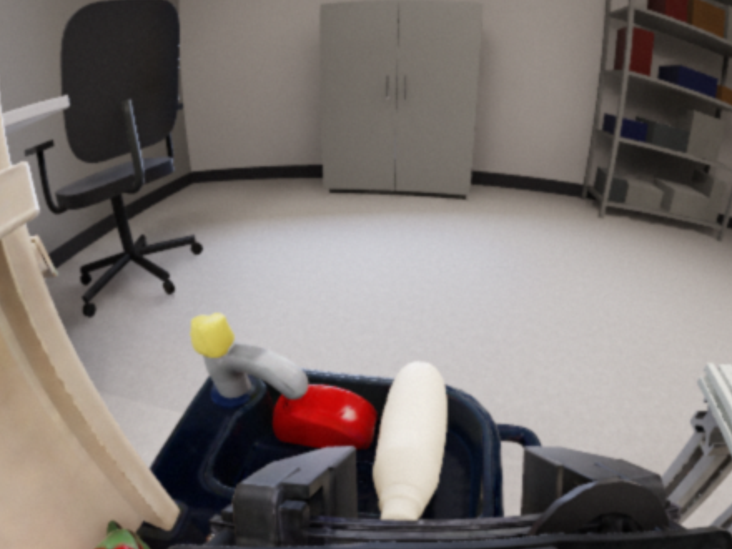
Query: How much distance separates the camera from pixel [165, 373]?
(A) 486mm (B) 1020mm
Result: B
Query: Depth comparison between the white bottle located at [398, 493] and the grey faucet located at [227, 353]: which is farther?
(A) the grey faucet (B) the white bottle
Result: A
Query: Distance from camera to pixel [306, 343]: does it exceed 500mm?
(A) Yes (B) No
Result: A
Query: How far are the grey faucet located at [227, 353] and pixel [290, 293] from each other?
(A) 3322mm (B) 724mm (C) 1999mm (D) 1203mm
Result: D
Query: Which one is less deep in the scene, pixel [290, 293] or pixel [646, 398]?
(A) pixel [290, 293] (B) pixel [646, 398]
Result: B
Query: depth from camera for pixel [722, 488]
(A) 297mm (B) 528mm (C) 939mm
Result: B
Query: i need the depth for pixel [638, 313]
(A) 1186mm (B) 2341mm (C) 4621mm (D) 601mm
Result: A
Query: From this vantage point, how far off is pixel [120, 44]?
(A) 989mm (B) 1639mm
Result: A
